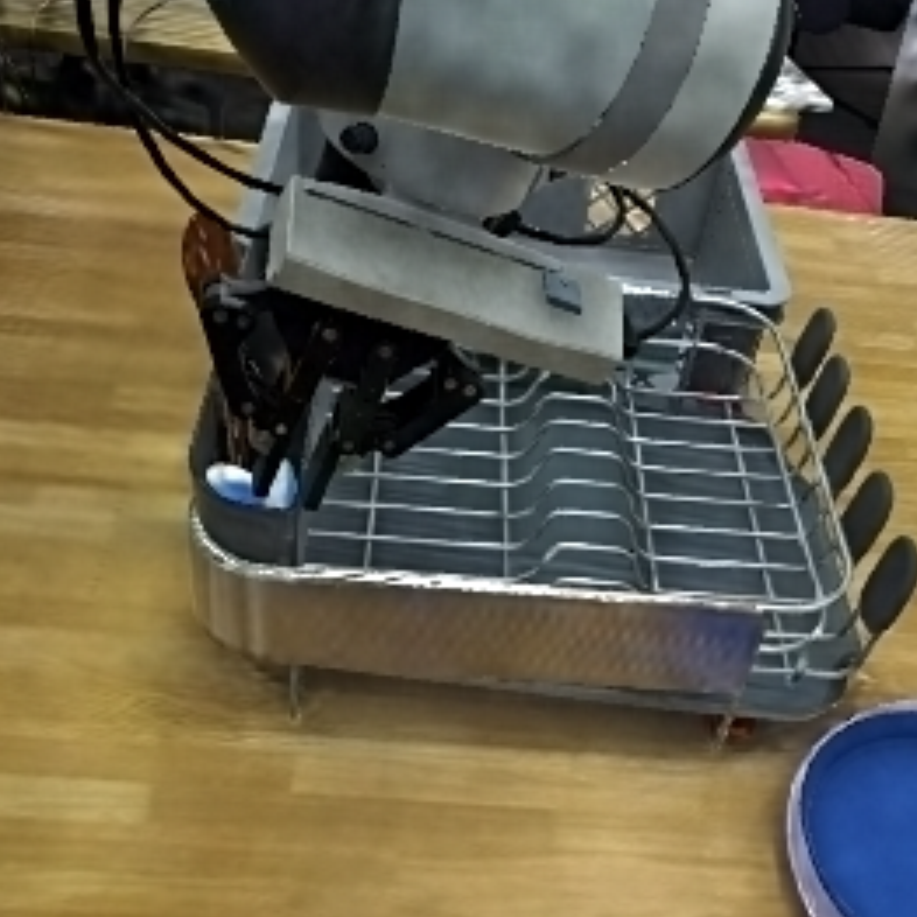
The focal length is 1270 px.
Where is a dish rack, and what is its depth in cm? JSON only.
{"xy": [719, 575], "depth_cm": 82.7}
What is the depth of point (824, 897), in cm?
67.9
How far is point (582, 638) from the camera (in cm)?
67.3
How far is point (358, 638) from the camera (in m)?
0.669
